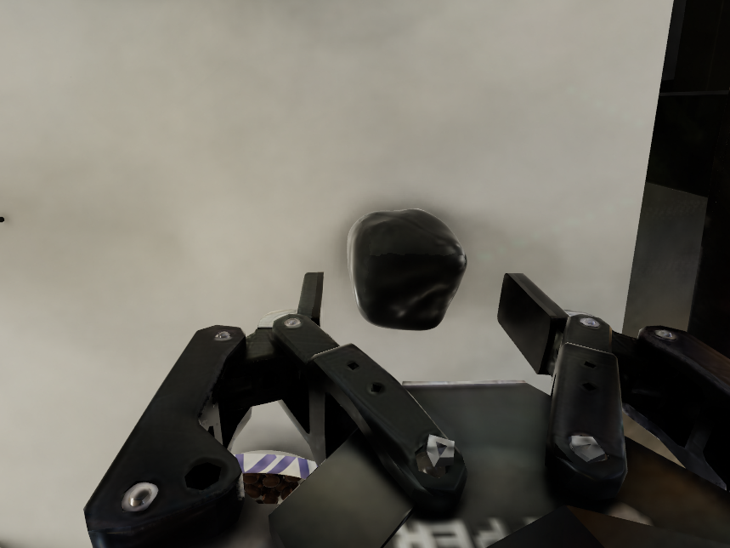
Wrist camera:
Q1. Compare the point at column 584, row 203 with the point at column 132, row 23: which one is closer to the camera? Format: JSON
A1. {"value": "point at column 132, row 23"}

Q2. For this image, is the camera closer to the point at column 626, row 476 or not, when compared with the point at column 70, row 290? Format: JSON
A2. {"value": true}

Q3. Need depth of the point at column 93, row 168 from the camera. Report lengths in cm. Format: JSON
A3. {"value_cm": 19.6}

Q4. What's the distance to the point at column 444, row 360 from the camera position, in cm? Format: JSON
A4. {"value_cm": 25.6}

